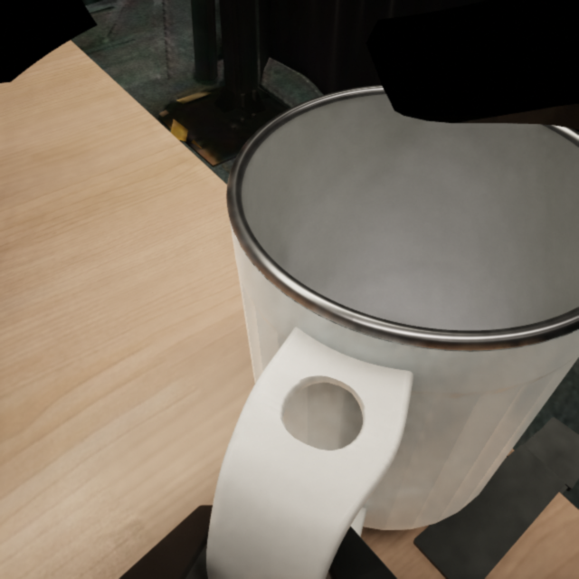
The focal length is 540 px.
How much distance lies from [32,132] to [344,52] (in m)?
1.325

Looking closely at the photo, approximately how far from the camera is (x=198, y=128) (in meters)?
1.546

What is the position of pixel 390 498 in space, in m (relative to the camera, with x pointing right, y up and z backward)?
(0.026, -0.053, -0.137)

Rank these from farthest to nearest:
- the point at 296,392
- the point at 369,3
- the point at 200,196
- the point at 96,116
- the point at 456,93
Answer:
the point at 369,3, the point at 96,116, the point at 200,196, the point at 296,392, the point at 456,93

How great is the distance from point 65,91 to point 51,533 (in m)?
0.299

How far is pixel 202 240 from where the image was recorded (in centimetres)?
27.2

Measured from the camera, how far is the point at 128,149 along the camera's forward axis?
324 millimetres

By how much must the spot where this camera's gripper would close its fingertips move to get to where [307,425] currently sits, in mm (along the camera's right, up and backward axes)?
(11, 19, -11)

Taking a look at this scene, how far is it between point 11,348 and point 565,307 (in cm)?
20.8

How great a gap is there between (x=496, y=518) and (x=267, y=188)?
134 mm

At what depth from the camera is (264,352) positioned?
0.121 metres

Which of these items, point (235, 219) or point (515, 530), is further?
point (515, 530)

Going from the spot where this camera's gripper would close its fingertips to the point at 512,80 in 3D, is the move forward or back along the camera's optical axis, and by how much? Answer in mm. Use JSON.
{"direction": "back", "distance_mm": 96}

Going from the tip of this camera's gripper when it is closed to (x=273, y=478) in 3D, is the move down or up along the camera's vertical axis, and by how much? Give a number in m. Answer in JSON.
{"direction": "up", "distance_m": 0.021}

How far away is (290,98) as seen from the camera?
1686 millimetres

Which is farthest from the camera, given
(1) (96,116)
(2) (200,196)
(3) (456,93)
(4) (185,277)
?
(1) (96,116)

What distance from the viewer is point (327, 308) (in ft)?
0.294

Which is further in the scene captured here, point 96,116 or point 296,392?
point 96,116

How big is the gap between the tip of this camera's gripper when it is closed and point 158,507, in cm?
8.2

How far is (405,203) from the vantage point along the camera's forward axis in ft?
0.541

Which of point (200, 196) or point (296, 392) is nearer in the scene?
point (296, 392)

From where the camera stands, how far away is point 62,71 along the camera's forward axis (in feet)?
1.272

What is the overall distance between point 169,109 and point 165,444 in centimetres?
157.2

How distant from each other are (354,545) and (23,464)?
5.74 inches

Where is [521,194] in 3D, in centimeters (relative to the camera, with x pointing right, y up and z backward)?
(6.1, 2.5, -14.3)

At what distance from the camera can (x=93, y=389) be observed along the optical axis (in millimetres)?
213

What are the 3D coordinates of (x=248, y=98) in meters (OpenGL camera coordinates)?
(-0.122, 0.569, -1.599)
